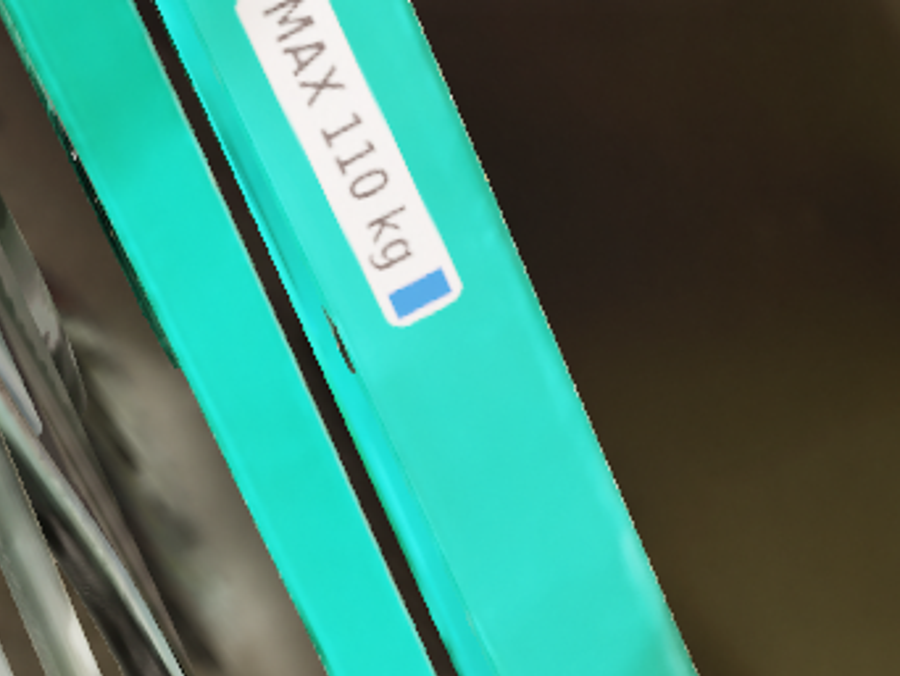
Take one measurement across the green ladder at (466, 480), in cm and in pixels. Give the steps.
True span ≈ 9.4 cm
Opposite edges: (387, 517), (591, 424)
Span in the image = √((591 − 387)² + (517 − 424)²) = 224 px
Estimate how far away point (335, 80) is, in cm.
240.6
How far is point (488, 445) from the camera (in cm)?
258.1
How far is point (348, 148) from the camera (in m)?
2.43
